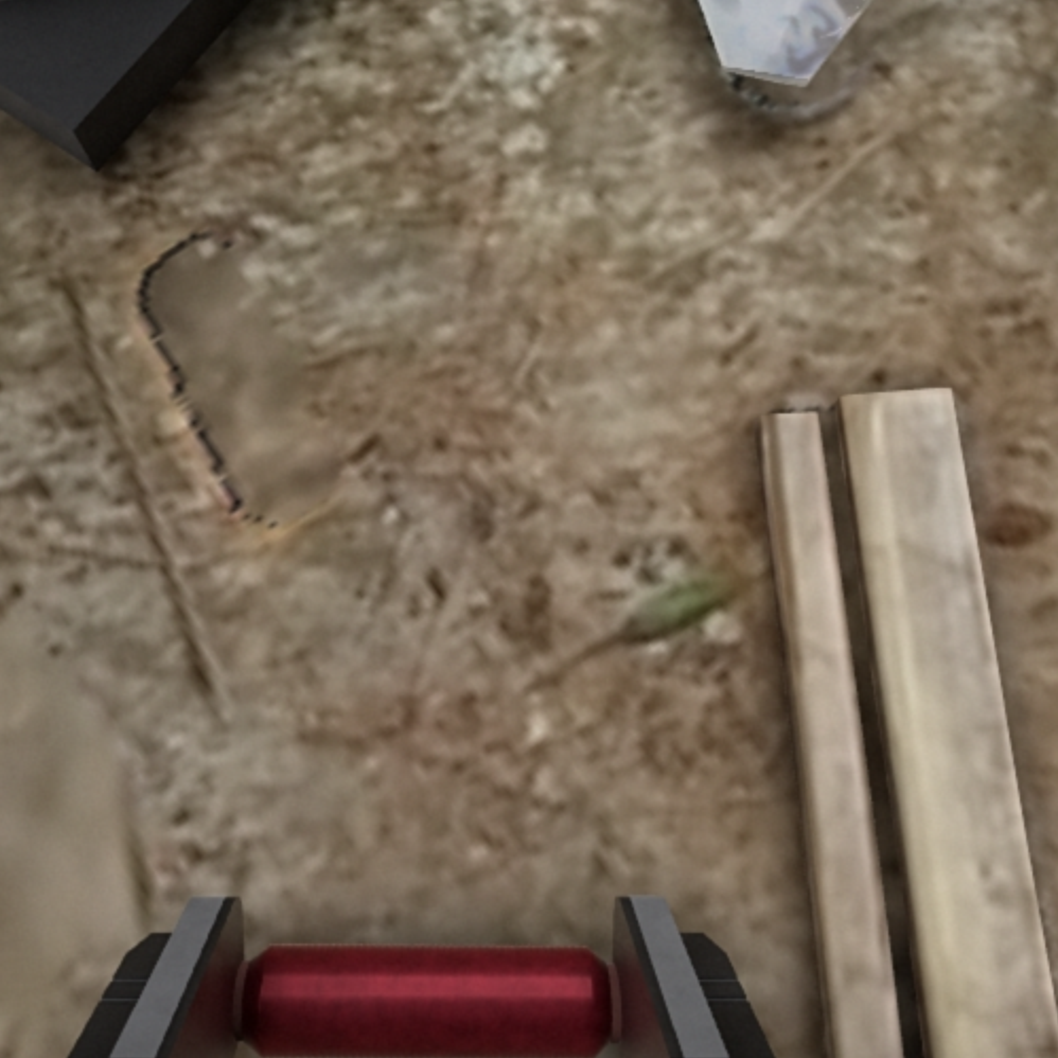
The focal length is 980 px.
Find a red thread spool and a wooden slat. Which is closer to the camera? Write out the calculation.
Red thread spool: at (480, 1008), depth ≈ 13.8 cm
Wooden slat: at (842, 766), depth ≈ 16.4 cm
Compare the depths: 13.8 < 16.4
Answer: red thread spool
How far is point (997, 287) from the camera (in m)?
0.193
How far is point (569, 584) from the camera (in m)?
0.179
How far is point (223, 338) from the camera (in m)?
0.192
